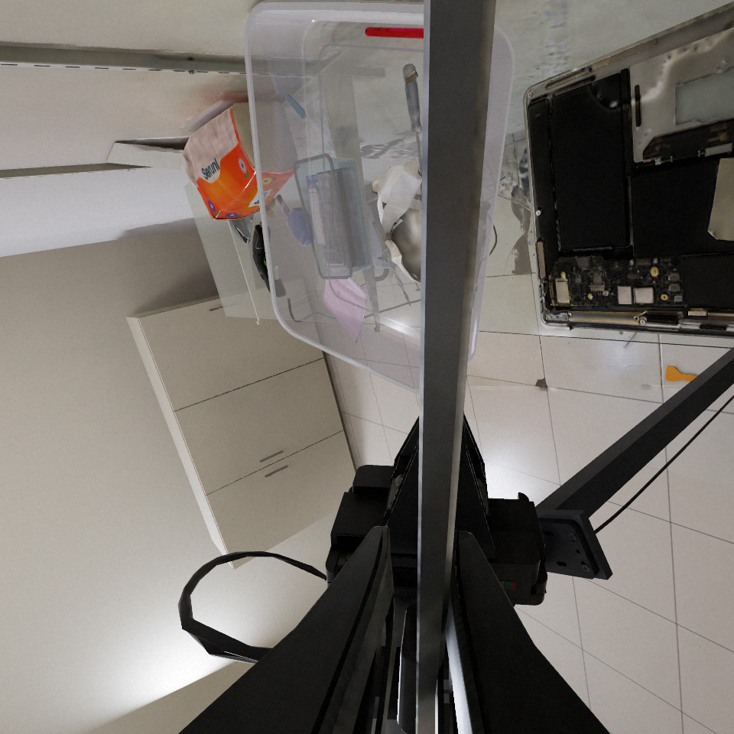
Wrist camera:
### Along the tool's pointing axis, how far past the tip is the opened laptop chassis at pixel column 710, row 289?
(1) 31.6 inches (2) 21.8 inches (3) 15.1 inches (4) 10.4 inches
4

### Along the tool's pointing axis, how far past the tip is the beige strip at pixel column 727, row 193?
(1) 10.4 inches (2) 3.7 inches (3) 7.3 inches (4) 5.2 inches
1

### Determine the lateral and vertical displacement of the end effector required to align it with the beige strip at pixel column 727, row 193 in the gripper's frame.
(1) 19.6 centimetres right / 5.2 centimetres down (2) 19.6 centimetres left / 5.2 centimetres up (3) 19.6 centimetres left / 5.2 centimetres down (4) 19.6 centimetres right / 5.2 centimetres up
4

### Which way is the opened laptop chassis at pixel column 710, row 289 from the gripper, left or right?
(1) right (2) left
1

